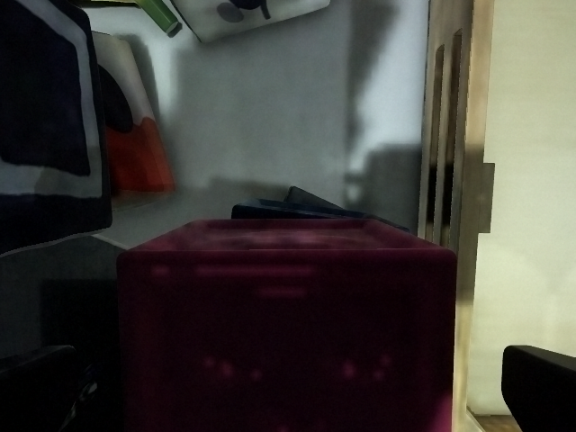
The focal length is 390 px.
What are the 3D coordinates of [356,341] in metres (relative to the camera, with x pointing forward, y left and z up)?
(0.063, -0.011, -0.020)

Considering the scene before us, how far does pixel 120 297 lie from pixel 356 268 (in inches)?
1.47

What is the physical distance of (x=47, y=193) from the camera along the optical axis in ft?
0.32

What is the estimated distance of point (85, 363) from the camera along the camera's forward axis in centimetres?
99.6

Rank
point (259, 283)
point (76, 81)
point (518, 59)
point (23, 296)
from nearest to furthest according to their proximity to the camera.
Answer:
point (259, 283)
point (76, 81)
point (518, 59)
point (23, 296)

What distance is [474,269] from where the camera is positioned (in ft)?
0.56

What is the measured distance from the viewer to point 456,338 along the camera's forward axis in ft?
0.57

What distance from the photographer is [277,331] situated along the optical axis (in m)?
0.06

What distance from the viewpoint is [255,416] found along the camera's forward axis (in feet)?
0.21

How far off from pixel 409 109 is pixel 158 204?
0.499 feet

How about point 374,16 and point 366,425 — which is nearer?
point 366,425

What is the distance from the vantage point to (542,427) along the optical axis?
61mm

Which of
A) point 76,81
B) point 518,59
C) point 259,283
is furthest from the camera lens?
point 518,59

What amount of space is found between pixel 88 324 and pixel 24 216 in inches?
41.07

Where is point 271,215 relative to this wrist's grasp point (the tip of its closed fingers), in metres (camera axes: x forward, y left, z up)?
(0.040, 0.005, 0.030)

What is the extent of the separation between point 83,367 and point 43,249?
1.051 feet

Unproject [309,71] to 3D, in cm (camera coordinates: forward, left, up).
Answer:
(21.5, -1.2, 8.1)

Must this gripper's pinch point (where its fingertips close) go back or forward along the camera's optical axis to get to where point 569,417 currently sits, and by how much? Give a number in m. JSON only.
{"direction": "back", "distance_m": 0.018}

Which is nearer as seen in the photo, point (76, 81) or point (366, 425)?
point (366, 425)

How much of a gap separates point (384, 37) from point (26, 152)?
0.19 m

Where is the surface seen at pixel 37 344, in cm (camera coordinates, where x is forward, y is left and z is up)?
(99.1, 64.5, -33.0)

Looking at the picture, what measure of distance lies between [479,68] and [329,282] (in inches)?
5.71

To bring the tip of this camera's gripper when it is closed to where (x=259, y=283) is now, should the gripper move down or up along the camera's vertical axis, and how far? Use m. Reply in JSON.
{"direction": "up", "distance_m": 0.020}

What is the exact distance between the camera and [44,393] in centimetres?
6.3

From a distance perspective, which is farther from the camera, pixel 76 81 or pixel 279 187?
pixel 279 187

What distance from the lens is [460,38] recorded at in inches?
7.09

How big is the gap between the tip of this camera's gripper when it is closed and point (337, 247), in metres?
0.03
